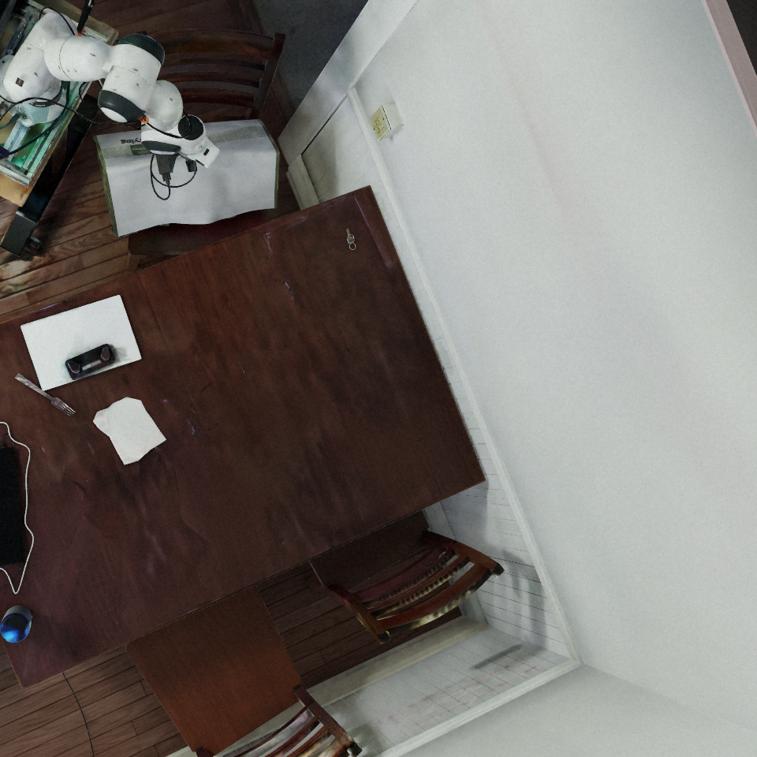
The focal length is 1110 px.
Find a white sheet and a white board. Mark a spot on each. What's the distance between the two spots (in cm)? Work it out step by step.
White sheet: at (138, 426), depth ≈ 325.5 cm
White board: at (81, 336), depth ≈ 323.6 cm
Gap in the image plane ≈ 30.9 cm
Depth gap = 325.5 - 323.6 = 1.9 cm
Straight-line distance = sqrt(gap in the image plane^2 + depth gap^2) = sqrt(30.9^2 + 1.9^2) = 31.0 cm
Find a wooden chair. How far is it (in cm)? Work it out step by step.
Position in the image: (205, 650)
Edge pixels: (182, 738), (294, 665)
Apparent size = sqrt((294 - 182)^2 + (738 - 665)^2) = 134 px
Real size ≈ 42.0 cm
Distance from the camera = focal length * real size / apparent size = 1110 * 42.0 / 134 = 347.9 cm
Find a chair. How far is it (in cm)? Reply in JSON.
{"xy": [186, 36], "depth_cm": 319.9}
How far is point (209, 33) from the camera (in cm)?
320.7
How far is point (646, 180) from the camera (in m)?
2.081
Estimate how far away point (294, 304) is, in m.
3.382
